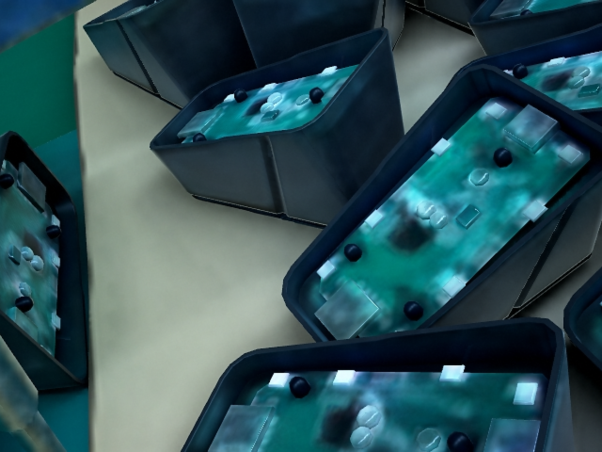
(1) How far does the camera sit from the surface at (310,205)? I need it in centimeters. Just the number.
Solution: 19.0
(2) I'm trying to tell which is farther from the camera, the surface at (515,8) or the surface at (129,369).
Solution: surface at (515,8)
(3) Give me the depth of the surface at (282,112). I need it in centimeters. Just the number.
Solution: 19.0
(4) Camera distance of the surface at (207,388)? I need it in centimeters. Just the number.
Solution: 17.0
(5) So how far away from us is the surface at (572,59) in this picture? I need it in centimeters. Just the number.
Solution: 19.3
(6) Need depth of the surface at (211,48) from the camera. I need it in centimeters. Just the number.
Solution: 22.9
(7) Estimate how far the surface at (129,369) lies from the surface at (282,112) in the physical scene. I need it in centimeters. Just the number.
Solution: 7.4
